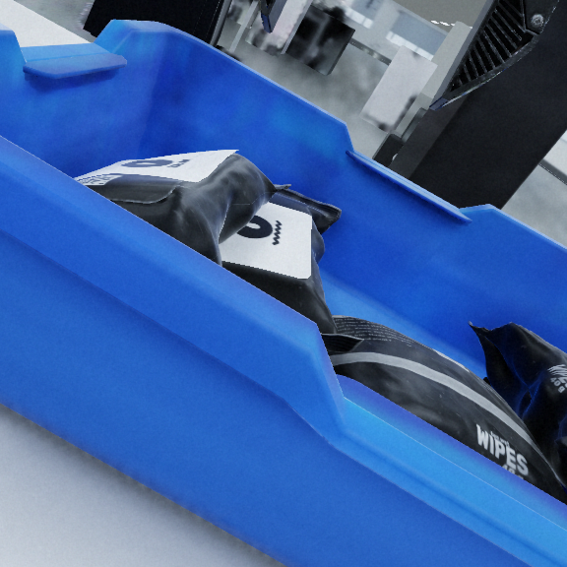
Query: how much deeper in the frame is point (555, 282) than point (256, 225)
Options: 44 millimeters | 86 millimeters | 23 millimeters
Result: 86 millimeters
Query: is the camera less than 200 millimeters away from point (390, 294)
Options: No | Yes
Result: No
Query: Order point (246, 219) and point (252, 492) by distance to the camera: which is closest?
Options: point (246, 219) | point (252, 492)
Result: point (252, 492)
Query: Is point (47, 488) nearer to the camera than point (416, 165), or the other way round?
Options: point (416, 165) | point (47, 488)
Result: point (47, 488)
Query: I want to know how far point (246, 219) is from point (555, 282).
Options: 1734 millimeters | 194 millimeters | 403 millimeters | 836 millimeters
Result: 194 millimeters
